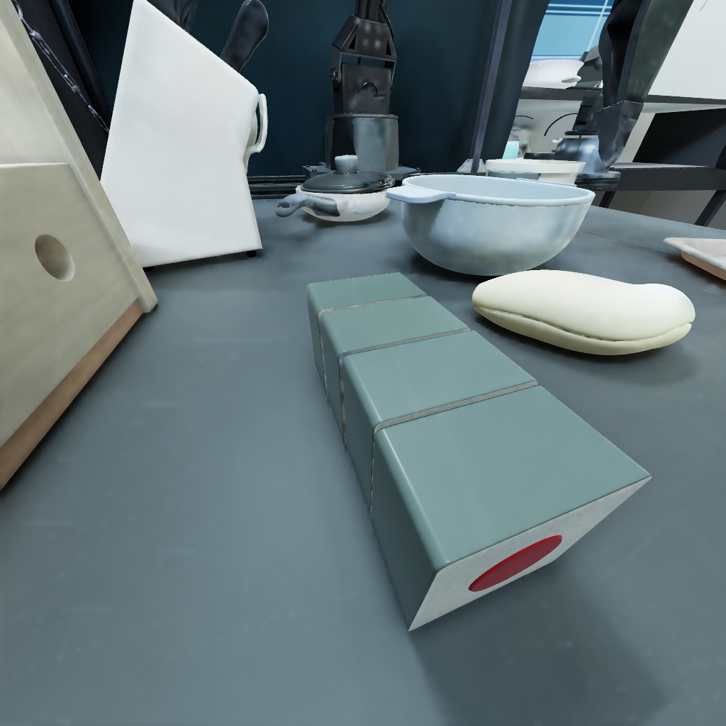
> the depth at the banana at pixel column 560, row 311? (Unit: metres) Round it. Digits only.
0.12
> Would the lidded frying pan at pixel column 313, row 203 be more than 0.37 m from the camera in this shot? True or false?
False
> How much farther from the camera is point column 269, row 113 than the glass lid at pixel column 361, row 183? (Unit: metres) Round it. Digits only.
0.27
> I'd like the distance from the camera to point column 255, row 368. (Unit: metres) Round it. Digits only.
0.12
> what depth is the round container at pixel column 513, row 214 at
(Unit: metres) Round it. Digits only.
0.15
